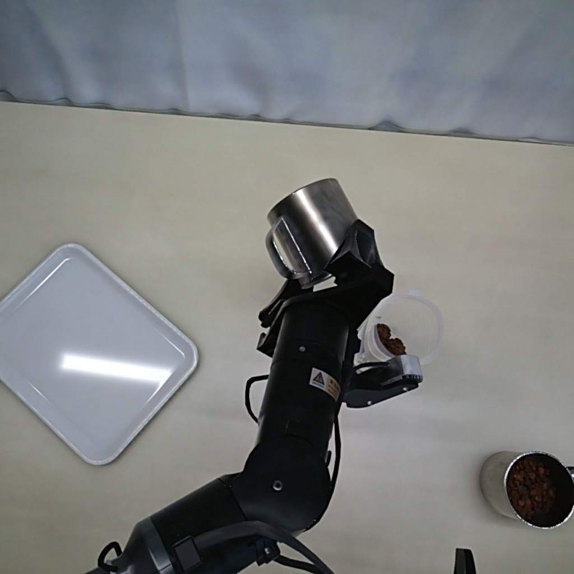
Question: Is it the kibble handful at (542, 486) or the point at (314, 260) that's farther from the camera?
Answer: the kibble handful at (542, 486)

Question: For this image, determine the depth of the white tray at (53, 356). A rough figure will do.
Answer: 67 centimeters

Question: Of the point at (25, 220) and the point at (389, 384), which has the smaller depth?
Answer: the point at (389, 384)

